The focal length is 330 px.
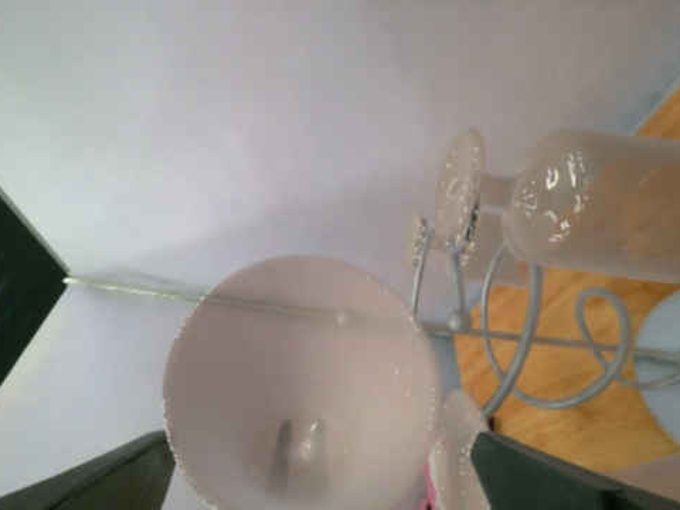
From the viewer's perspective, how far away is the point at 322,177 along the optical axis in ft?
1.65

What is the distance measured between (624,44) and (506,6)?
0.13 metres

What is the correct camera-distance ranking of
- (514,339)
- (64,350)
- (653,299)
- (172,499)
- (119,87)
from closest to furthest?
(514,339), (653,299), (119,87), (172,499), (64,350)

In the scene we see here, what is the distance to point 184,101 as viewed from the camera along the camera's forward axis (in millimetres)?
416

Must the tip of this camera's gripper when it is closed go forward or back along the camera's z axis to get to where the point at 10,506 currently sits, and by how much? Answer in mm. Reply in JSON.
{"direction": "back", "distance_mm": 48}

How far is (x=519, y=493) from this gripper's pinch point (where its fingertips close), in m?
0.05

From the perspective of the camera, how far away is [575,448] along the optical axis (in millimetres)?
418

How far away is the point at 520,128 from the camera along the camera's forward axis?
434 mm

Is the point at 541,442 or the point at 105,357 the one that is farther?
the point at 105,357

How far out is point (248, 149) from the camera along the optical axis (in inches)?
18.46

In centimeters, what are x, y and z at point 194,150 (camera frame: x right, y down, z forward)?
(-21.9, -15.6, 47.4)

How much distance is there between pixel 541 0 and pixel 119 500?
1.523 feet

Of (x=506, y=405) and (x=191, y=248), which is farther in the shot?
(x=191, y=248)

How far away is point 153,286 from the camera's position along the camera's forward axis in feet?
2.54

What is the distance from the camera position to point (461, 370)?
2.364 ft

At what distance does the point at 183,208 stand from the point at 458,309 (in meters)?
0.53

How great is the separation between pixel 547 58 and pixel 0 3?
0.60 metres

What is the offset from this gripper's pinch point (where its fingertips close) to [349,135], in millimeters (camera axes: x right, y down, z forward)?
(14, -212, 352)

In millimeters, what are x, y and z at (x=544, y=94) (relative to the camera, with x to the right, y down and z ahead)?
(231, -185, 402)

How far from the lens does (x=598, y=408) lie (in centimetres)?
39.6

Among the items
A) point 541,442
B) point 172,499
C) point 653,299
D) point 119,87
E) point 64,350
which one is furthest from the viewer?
point 64,350

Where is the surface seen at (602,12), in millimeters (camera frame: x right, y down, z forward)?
(248, -233, 342)

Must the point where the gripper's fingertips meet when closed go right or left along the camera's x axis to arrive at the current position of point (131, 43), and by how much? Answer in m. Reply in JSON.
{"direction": "left", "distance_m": 0.241}

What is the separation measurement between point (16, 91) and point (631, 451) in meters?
0.84

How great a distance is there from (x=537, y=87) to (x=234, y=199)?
437 mm

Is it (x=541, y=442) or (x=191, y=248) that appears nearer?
(x=541, y=442)

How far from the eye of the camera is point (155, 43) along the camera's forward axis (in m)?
0.36
